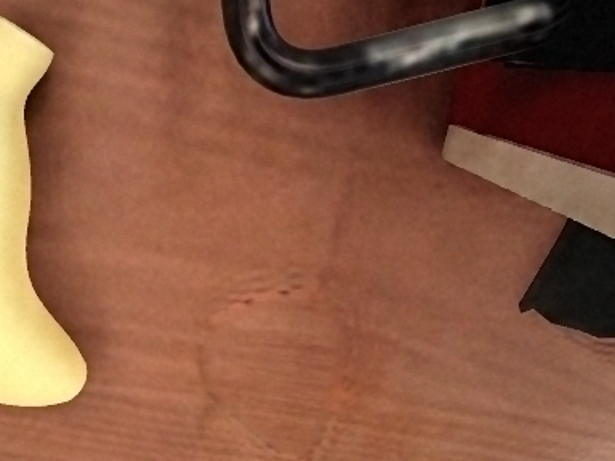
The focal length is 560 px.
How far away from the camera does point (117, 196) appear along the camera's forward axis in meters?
0.140

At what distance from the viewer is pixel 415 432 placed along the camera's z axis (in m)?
0.186

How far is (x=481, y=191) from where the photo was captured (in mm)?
163

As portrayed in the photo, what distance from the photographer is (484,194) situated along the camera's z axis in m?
0.163

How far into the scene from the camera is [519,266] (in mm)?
173

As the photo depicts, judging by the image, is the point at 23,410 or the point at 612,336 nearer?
the point at 23,410

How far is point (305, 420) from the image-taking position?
0.175 m

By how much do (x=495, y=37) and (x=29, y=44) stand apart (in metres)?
0.086

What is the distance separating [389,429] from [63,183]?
4.91 inches

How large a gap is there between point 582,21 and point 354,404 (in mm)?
116

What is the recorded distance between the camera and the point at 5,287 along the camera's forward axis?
4.61 inches

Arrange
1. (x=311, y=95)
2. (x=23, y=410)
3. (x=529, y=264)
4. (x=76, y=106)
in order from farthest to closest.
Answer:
(x=529, y=264), (x=23, y=410), (x=76, y=106), (x=311, y=95)

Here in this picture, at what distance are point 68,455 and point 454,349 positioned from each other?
0.402 ft

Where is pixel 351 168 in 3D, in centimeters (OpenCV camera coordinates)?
(1.0, -1.5, 15.3)

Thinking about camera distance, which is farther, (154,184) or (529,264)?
(529,264)

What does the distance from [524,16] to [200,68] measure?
6.8cm

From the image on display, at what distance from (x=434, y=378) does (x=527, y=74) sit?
0.310ft

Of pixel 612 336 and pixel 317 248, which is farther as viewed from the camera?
pixel 612 336

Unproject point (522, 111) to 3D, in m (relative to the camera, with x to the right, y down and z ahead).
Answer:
(0.040, -0.022, 0.123)

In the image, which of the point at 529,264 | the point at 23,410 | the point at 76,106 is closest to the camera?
the point at 76,106

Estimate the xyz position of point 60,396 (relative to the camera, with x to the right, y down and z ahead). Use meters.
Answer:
(-0.064, 0.043, 0.135)

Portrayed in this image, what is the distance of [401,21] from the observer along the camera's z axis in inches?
5.66

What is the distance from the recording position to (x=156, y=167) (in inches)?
5.53
